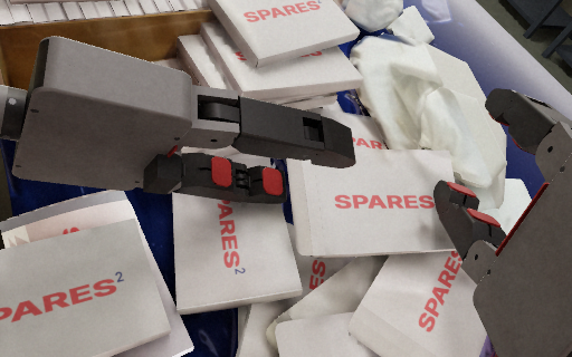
Estimate how far from the lens the white box at (201, 66) is. Say it as you would aloud.
Five hundred eighty-one millimetres
depth from camera for the surface at (564, 134)
Say it as you would aloud.
Three hundred sixty-eight millimetres
distance from camera to the surface at (114, 113)? Say it as you would aloud.
Three hundred twenty-eight millimetres
The surface at (73, 222) to the surface at (430, 63), how far? Say it as you would aloud.
Six hundred seventy-five millimetres
Is the surface at (430, 63) nearer to the camera than the surface at (35, 306), or the other way round?
The surface at (35, 306)
